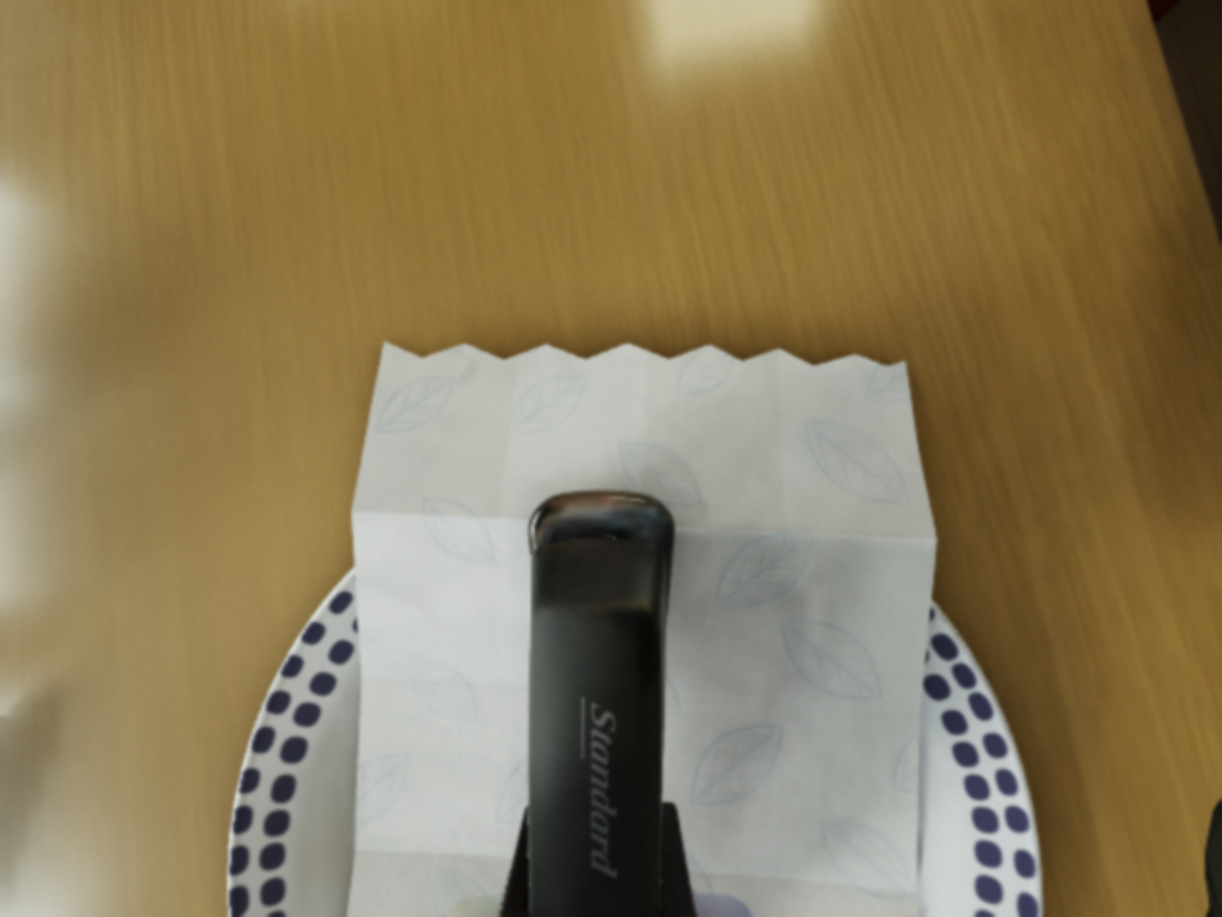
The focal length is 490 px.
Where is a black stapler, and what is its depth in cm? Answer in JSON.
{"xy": [583, 753], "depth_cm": 9.8}
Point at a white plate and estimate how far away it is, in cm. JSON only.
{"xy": [312, 761], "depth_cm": 17.0}
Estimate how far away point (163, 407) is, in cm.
19.7
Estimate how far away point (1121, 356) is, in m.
0.185
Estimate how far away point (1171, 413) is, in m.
0.183
